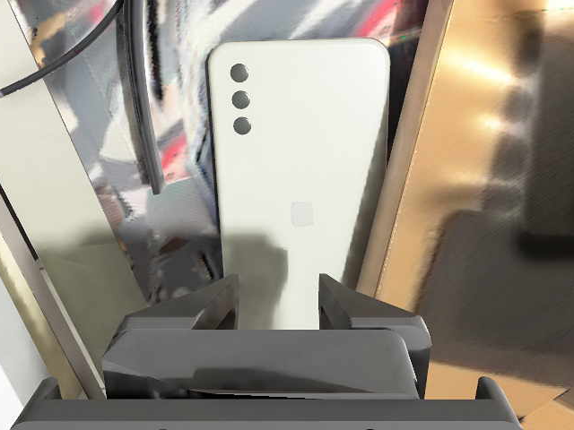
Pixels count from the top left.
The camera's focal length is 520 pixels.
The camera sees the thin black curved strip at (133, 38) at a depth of 8 in.
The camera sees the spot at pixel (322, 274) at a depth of 8 in.
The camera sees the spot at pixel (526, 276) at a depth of 9 in.
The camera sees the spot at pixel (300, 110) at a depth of 9 in.
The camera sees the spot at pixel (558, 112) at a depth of 8 in.
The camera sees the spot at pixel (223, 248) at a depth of 10 in.
